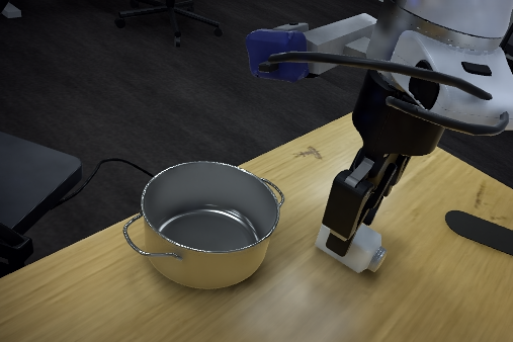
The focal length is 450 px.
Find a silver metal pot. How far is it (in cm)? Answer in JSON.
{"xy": [236, 220], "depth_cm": 47.1}
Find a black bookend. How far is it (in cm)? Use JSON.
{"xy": [477, 229], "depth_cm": 56.2}
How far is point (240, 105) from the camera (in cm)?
233.3
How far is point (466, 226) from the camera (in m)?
0.562
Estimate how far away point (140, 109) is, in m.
2.082
